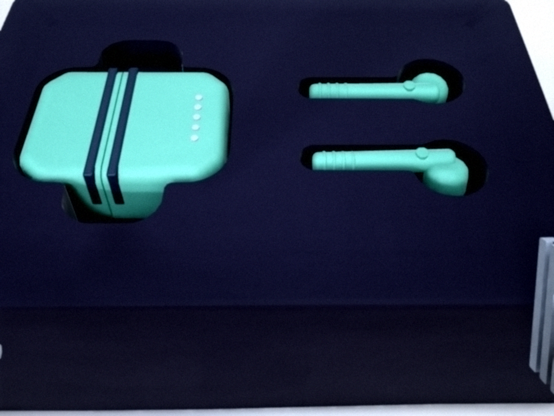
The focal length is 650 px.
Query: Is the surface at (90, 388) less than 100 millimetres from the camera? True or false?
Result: False
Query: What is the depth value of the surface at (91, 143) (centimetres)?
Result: 17.3 centimetres
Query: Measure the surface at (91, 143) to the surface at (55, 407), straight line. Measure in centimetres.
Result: 7.1 centimetres
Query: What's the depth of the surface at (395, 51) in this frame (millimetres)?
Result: 200 millimetres
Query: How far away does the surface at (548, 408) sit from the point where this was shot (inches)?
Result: 7.0 inches
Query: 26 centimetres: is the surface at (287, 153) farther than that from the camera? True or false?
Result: False
